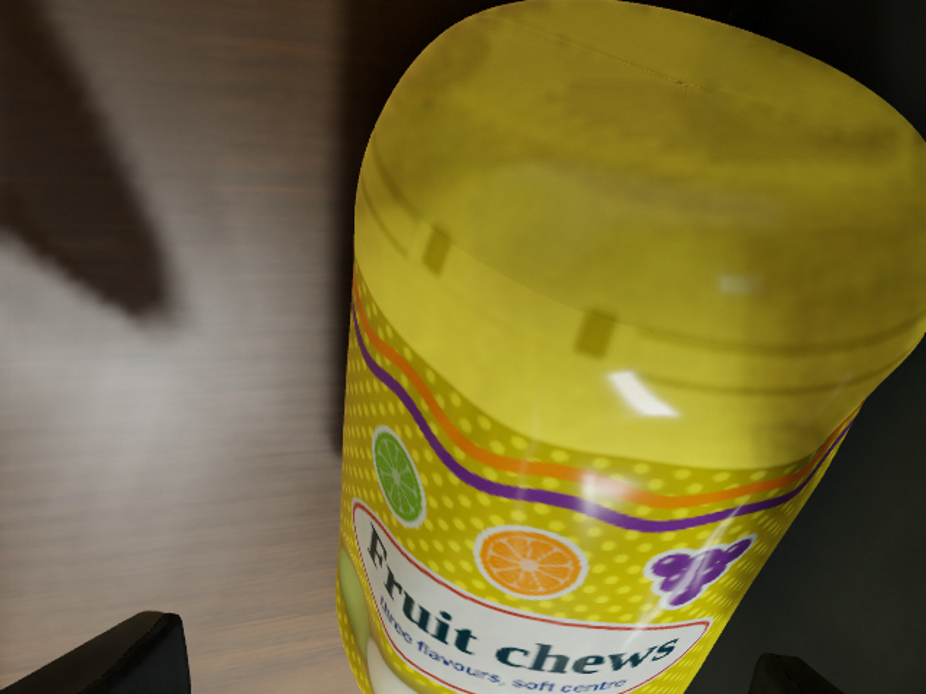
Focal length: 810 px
To bring the fingertips to the spot at (722, 55), the gripper must move 1.0 inches right, 2.7 inches up and 0.6 inches forward.
To bring the fingertips to the spot at (3, 305), the gripper must move 2.3 inches left, 1.5 inches up and 0.7 inches forward.
The remaining forward travel before the fingers are even with the spot at (314, 584) is 2.1 inches.
